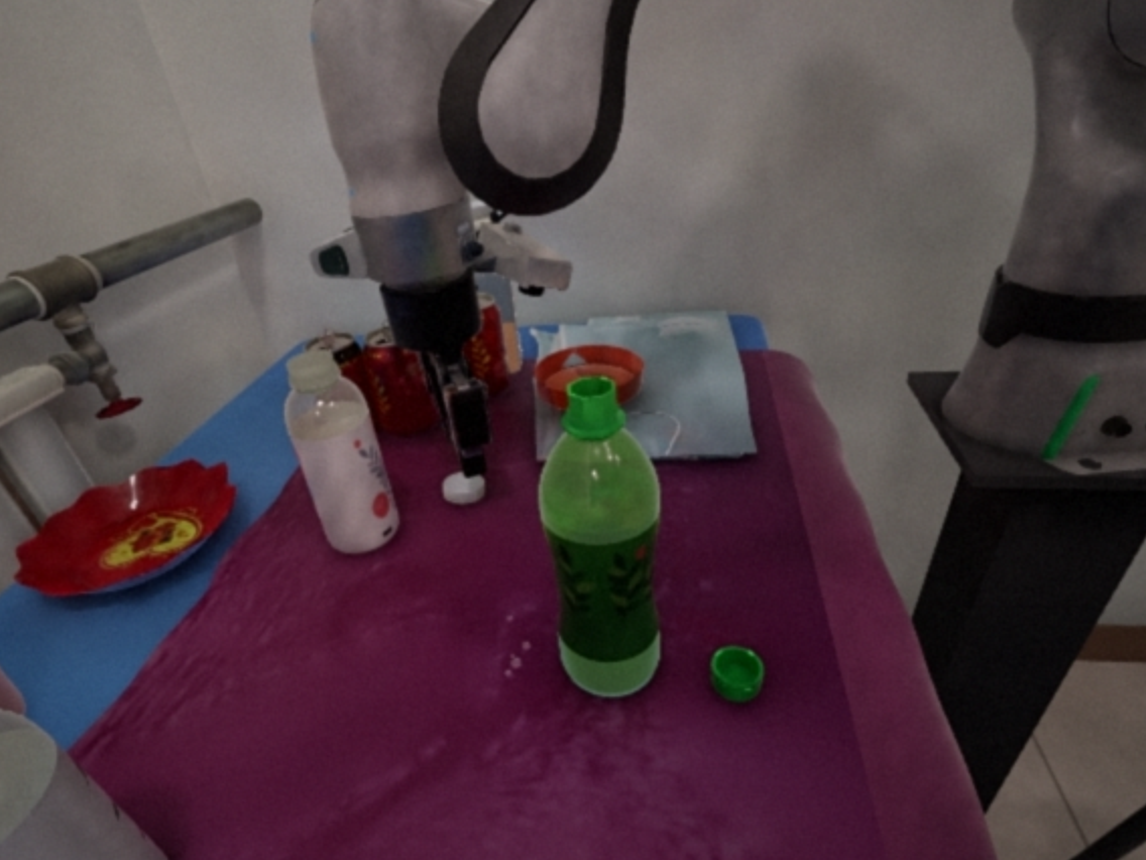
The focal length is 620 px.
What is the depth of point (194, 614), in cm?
50.6
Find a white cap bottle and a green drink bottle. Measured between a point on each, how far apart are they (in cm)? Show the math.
White cap bottle: pixel (317, 418), depth ≈ 47.0 cm
Green drink bottle: pixel (614, 596), depth ≈ 34.0 cm
Offset across the image ≈ 23.2 cm
Depth offset = 47.0 − 34.0 = 13.0 cm
Distance = √(offset across the image² + depth offset²) = √(23.2² + 13.0²) = 26.6 cm
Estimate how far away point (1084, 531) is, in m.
0.566
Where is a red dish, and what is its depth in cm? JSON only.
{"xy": [103, 523], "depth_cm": 62.8}
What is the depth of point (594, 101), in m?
0.319
